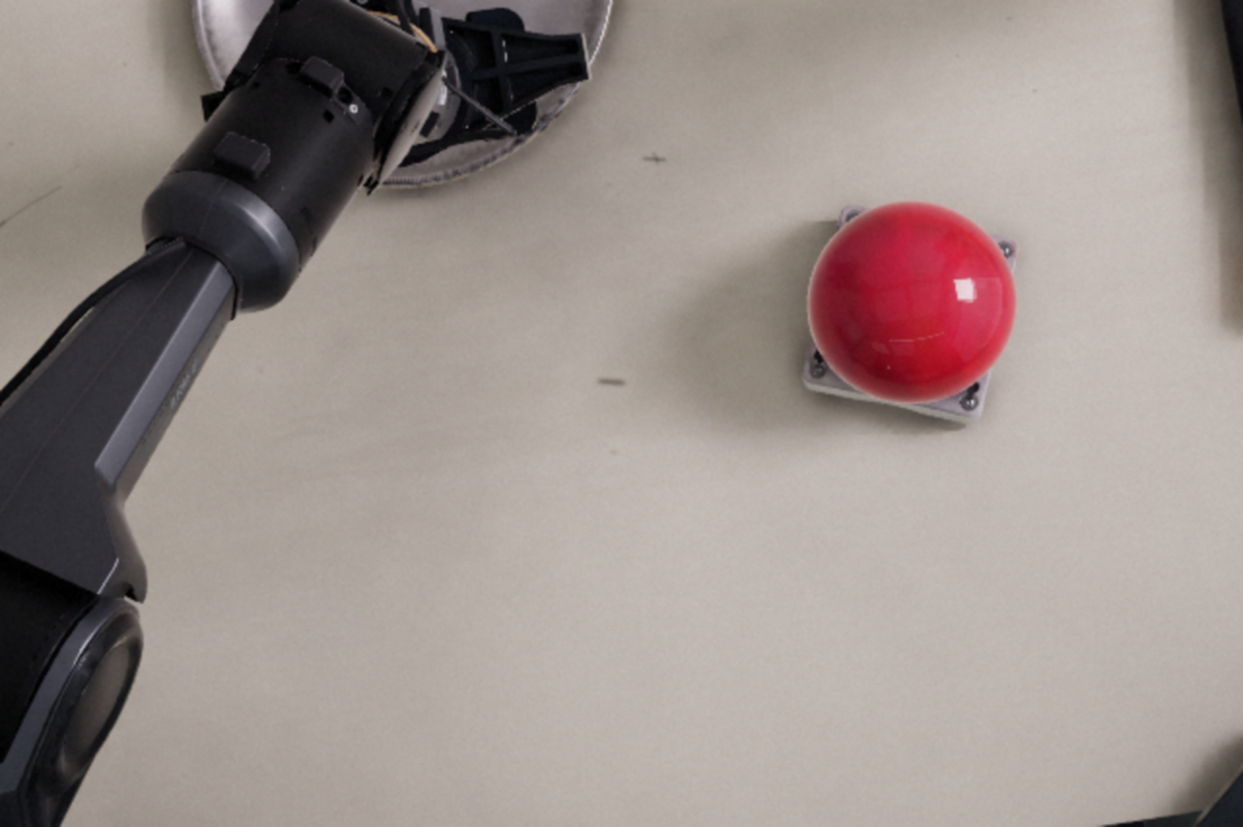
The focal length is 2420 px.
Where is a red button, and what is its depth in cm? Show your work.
Location: (954, 307)
Endpoints: (810, 283), (1013, 326)
Size in the image = √((1013 - 810)² + (326 - 283)²) = 208 px
Real size ≈ 8.9 cm
Distance from the camera = focal length × real size / size in the image = 2420 × 8.9 / 208 = 103.5 cm
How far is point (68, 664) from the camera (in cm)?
70.2
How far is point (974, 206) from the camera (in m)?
1.11
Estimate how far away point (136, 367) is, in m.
0.76
